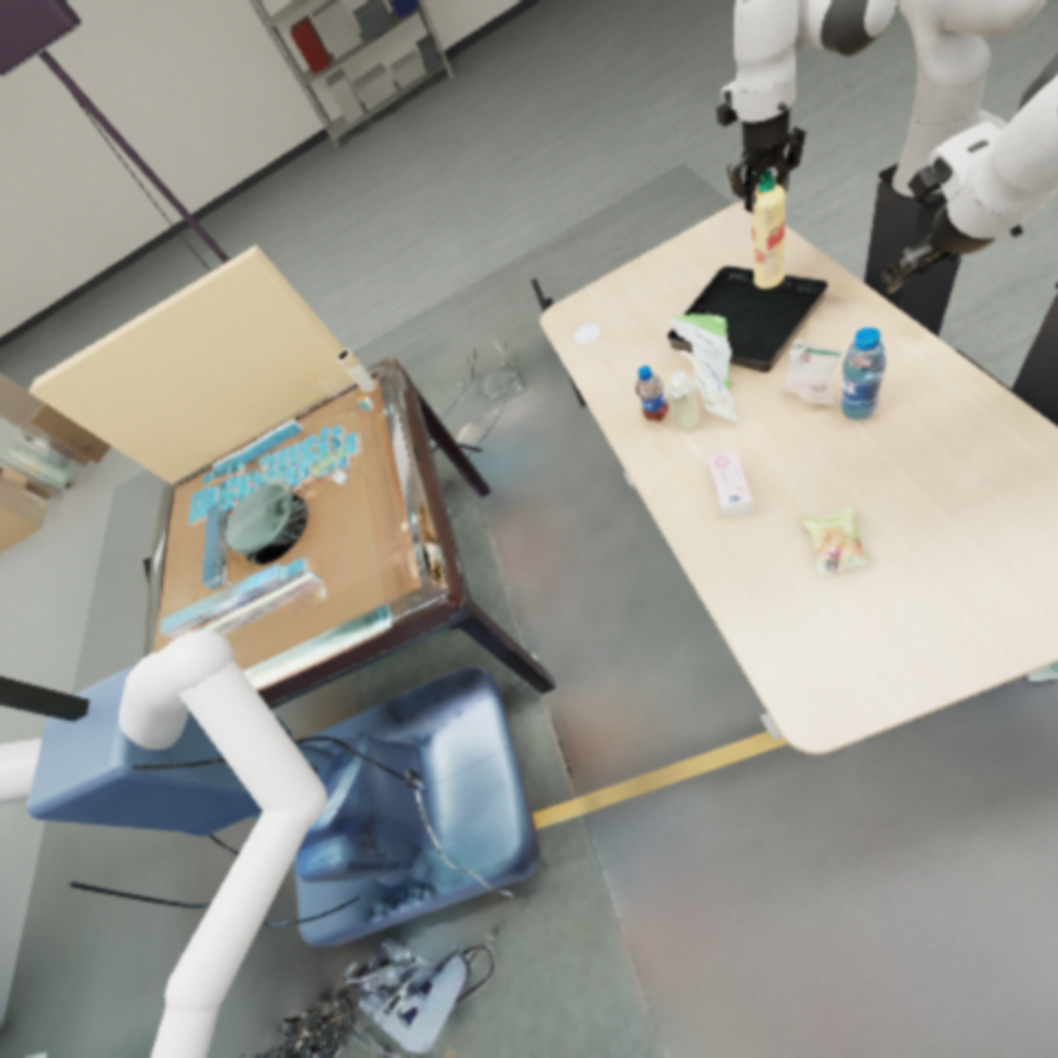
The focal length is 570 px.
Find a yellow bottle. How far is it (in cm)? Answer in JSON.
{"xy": [770, 206], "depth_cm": 105.1}
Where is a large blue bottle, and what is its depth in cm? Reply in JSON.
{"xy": [856, 366], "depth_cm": 105.7}
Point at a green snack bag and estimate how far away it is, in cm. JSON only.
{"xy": [840, 543], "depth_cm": 103.4}
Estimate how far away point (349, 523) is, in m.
1.552
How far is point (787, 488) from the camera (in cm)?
115.4
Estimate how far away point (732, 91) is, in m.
0.949
